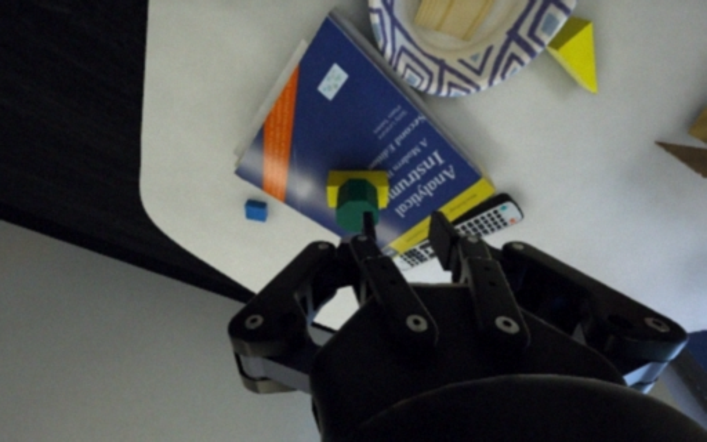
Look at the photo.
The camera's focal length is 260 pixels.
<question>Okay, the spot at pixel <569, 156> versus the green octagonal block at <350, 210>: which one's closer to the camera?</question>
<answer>the green octagonal block at <350, 210></answer>
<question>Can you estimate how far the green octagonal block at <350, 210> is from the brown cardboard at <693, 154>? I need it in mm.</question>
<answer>347 mm</answer>
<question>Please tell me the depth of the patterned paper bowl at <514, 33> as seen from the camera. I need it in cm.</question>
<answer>21.2 cm</answer>
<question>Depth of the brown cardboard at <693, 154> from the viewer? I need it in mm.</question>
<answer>255 mm</answer>
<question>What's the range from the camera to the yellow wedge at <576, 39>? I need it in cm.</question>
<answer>20.4 cm</answer>
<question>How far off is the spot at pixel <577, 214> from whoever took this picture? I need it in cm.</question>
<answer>36.9 cm</answer>
